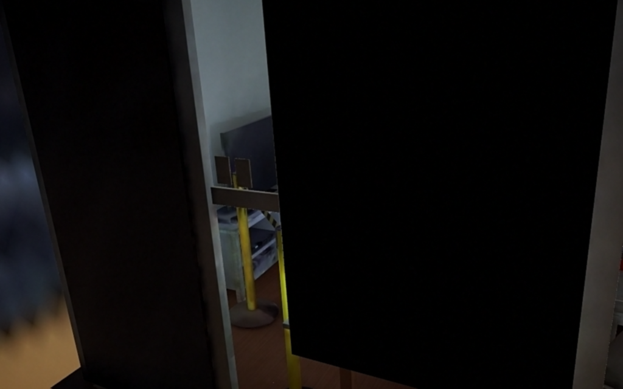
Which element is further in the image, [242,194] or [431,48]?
[242,194]

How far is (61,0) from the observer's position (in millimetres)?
2134

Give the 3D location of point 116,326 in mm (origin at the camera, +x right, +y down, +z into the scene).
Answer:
(-993, 674, 2651)

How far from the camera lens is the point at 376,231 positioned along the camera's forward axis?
1667 millimetres

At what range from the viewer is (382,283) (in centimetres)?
171.5

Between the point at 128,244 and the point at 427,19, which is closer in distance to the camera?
the point at 427,19

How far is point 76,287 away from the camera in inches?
106.73

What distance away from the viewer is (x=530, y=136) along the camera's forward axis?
1.364 metres

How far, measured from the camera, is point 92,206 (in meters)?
2.447

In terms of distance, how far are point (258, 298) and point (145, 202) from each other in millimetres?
1698

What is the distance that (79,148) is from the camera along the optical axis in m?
2.364

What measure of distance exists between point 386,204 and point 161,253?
1.164 m

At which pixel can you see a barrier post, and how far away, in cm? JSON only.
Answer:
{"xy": [247, 310], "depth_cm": 351.5}

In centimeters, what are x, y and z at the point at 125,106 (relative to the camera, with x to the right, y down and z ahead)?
(-77.0, -36.3, 214.9)

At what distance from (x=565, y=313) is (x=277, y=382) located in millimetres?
1823

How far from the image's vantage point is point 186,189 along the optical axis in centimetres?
214.3

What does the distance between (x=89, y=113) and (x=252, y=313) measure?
1769 millimetres

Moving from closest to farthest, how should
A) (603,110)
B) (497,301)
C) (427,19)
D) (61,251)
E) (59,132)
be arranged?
(603,110), (427,19), (497,301), (59,132), (61,251)
